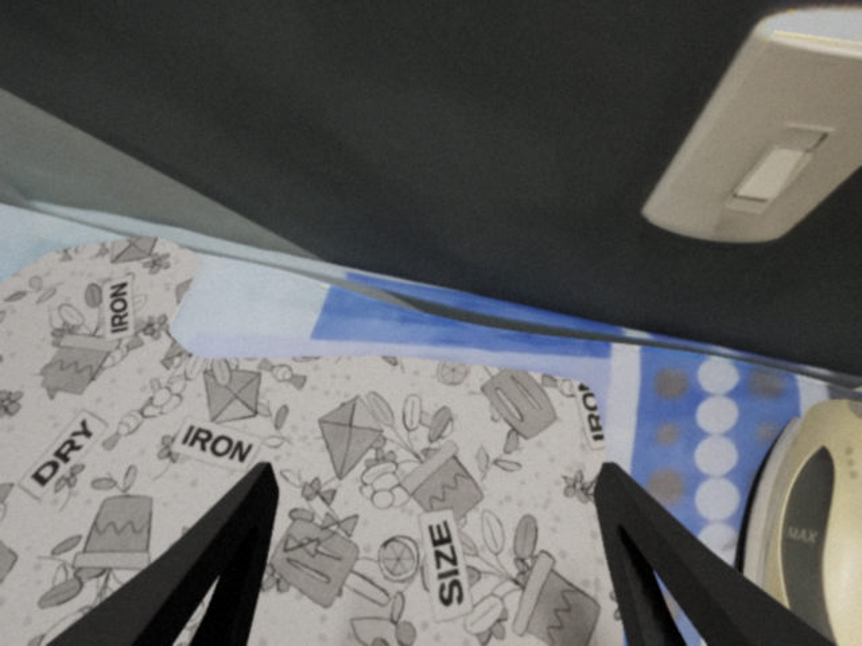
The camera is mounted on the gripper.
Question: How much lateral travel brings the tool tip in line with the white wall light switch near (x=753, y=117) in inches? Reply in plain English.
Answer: That's 5.5 inches right.

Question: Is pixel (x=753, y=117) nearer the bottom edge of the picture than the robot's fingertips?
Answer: No.

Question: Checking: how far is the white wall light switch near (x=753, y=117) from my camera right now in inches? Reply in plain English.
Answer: Estimated at 7.5 inches.

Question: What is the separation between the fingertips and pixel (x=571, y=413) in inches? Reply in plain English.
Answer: 9.1 inches.

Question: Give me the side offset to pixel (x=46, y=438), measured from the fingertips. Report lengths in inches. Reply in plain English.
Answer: Roughly 11.1 inches left for pixel (x=46, y=438).

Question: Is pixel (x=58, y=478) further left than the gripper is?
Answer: Yes

